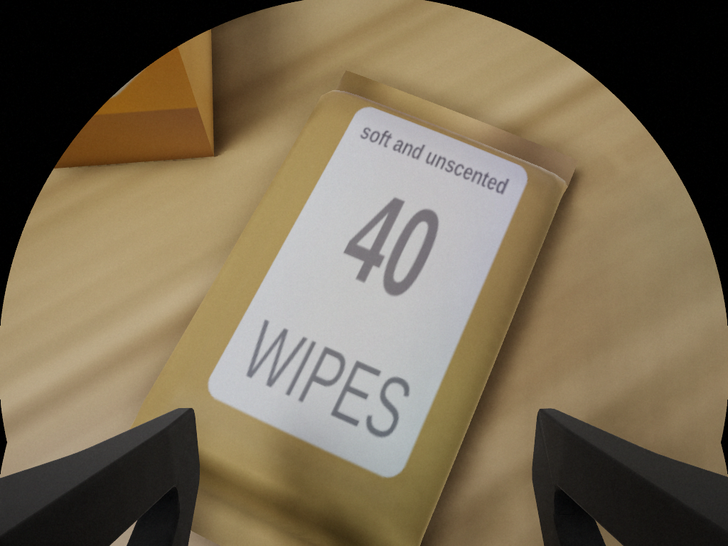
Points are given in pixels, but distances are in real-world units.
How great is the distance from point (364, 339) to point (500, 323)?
33 mm

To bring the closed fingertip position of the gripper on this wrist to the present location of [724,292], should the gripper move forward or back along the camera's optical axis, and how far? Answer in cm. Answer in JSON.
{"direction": "back", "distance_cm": 11.7}

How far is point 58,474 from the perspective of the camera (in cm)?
8.7

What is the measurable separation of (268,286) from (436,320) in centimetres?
4.1

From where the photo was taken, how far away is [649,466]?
9.0cm

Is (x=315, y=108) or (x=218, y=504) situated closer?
(x=218, y=504)

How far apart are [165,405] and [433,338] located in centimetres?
6.3

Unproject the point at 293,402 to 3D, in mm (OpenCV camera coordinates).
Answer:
(-16, 29, 174)

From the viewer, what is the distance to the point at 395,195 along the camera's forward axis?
19.3 centimetres

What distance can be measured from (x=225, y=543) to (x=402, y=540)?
0.040 meters

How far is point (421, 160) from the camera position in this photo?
19.7 cm

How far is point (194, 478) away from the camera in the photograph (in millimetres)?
130

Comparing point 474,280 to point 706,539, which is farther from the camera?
point 474,280

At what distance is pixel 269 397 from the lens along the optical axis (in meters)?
0.174

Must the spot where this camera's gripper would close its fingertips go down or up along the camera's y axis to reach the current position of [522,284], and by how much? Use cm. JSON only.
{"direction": "up", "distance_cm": 2.6}

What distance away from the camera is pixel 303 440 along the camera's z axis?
171mm

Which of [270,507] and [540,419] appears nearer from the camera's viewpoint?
[540,419]

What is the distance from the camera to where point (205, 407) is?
17.3cm

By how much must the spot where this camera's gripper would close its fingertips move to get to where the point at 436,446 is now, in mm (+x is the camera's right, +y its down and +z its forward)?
(16, 10, 38)

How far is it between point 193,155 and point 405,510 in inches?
4.86

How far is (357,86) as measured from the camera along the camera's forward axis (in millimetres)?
228

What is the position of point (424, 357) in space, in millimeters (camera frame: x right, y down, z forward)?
(14, 20, 178)

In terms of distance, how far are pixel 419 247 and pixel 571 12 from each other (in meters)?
0.172

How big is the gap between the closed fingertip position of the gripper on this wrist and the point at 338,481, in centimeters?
3.8

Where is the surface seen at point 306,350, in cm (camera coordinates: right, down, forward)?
(-1.3, 1.8, 17.9)

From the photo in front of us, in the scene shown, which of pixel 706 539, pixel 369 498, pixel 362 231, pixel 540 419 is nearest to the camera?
pixel 706 539

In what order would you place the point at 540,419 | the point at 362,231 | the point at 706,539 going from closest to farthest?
the point at 706,539 < the point at 540,419 < the point at 362,231
